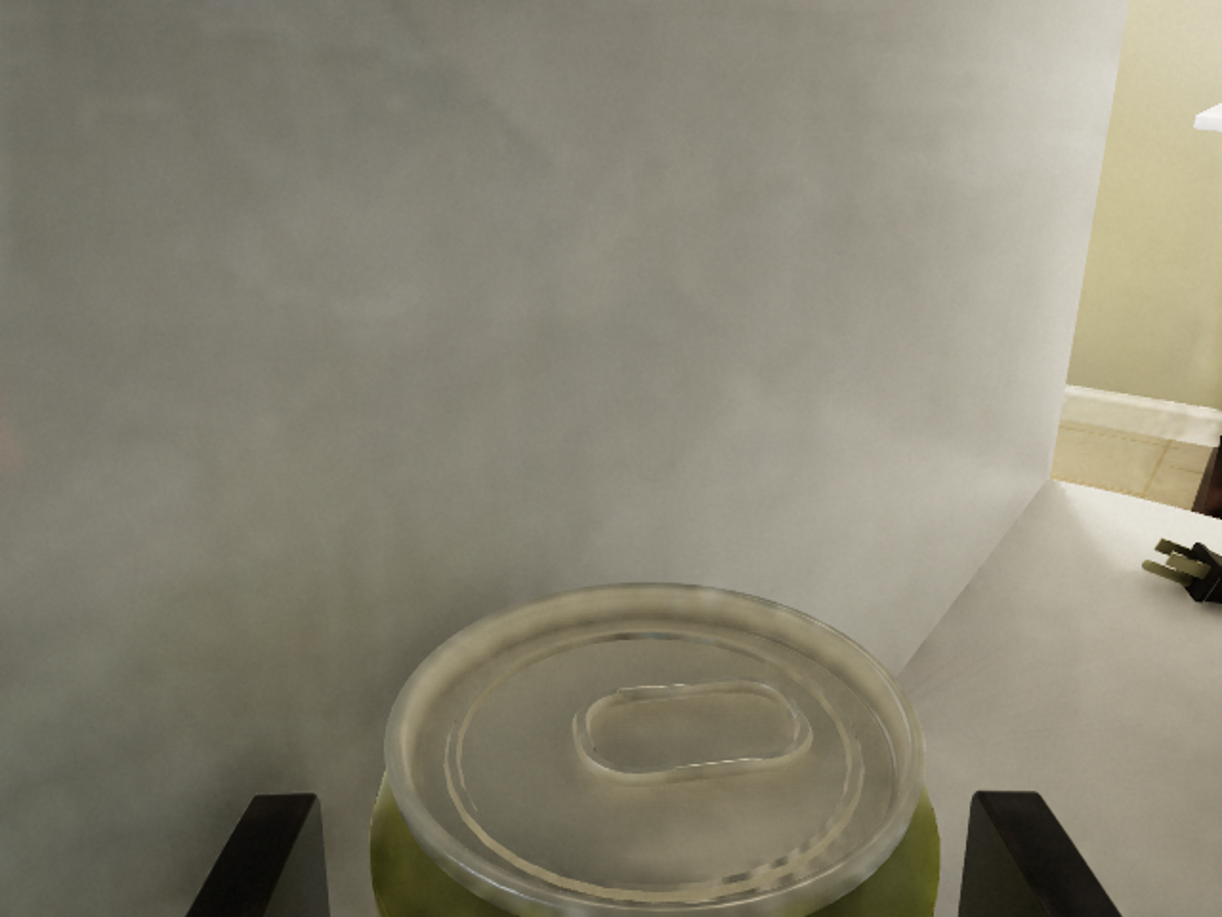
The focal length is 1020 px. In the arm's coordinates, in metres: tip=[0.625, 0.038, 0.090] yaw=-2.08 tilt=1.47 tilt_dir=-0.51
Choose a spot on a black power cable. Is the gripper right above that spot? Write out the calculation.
Black power cable: pixel (1203, 583)
Spot straight below the gripper: below the image
Offset right in the image ≈ 0.231 m
Offset up in the image ≈ 0.257 m
Image right, in the arm's axes = (cos(yaw), sin(yaw)) = (cos(-2.08), sin(-2.08)) = (-0.487, -0.873)
Image up, in the arm's axes = (-sin(yaw), cos(yaw)) = (0.873, -0.487)
Move = offset right * image right + offset up * image up = 0.231 * (-0.487, -0.873) + 0.257 * (0.873, -0.487) = (0.112, -0.327) m
Goal = tip + move = (0.625, 0.038) + (0.112, -0.327) = (0.737, -0.289) m
Distance to move = sqrt(0.112^2 + (-0.327)^2) = 0.346 m
Lined up (within 0.02 m)? 0.346 >= 0.02, so no
